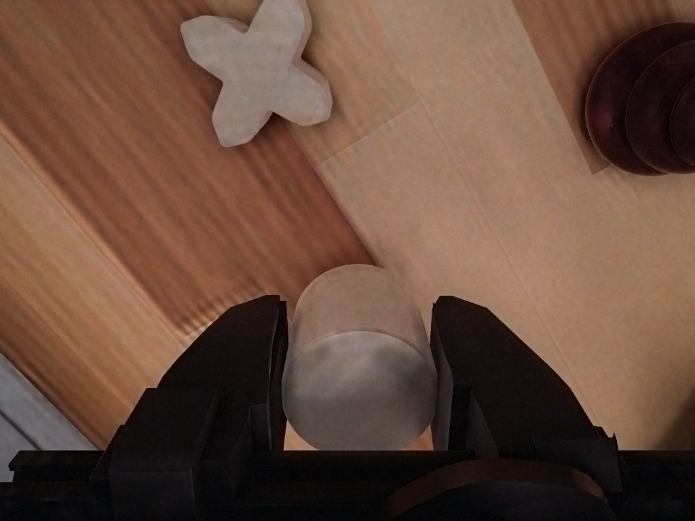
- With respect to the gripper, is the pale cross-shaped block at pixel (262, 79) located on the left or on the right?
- left
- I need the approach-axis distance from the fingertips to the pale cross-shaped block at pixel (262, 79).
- ~0.5 in
